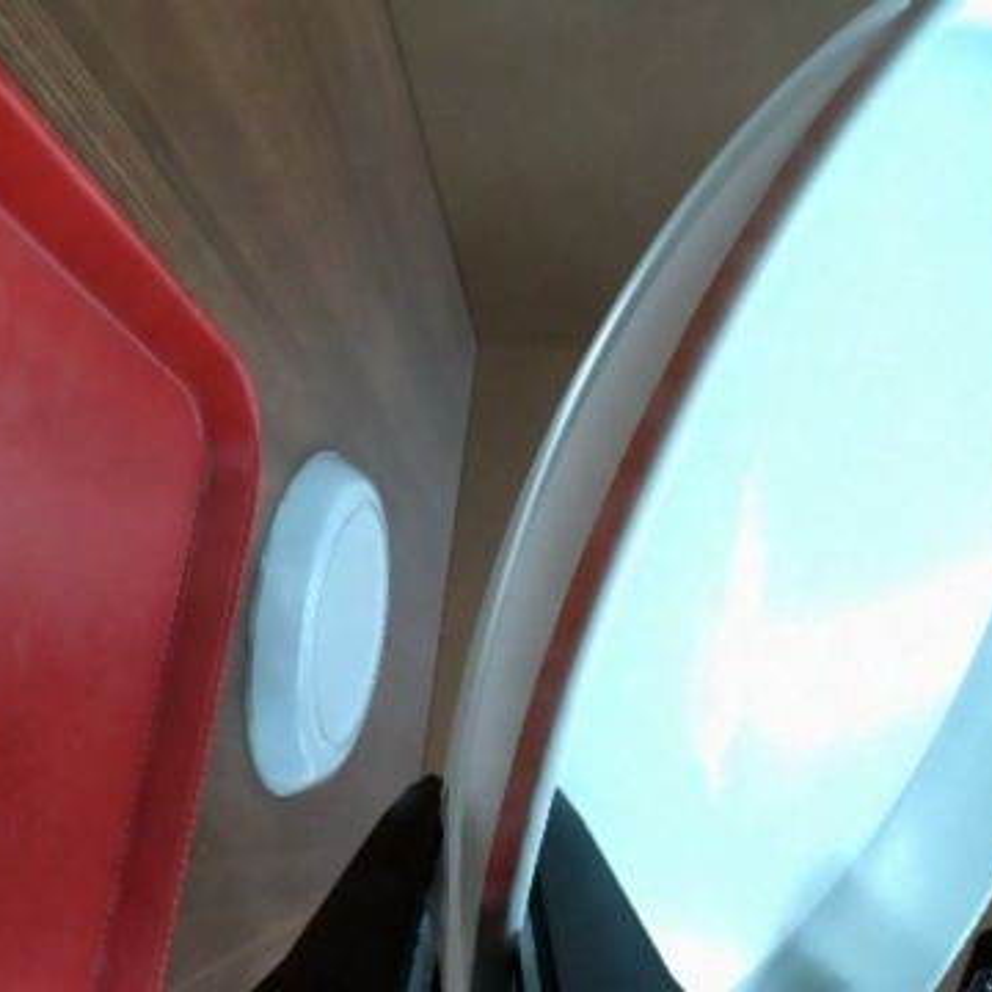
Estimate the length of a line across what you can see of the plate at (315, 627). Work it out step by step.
Real size ≈ 17.2 cm
Edge pixels: (292, 793), (341, 455)
Size in pixels = √((341 − 292)² + (793 − 455)²) = 342 px
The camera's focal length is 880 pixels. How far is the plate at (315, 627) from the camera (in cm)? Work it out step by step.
Distance from the camera = focal length × real size / size in pixels = 880 × 17.2 / 342 = 44.3 cm
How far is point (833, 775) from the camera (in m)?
0.153
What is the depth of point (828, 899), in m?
0.178
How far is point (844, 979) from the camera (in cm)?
17.1
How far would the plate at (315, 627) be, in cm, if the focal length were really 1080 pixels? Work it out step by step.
Distance from the camera = focal length × real size / size in pixels = 1080 × 17.2 / 342 = 54.3 cm
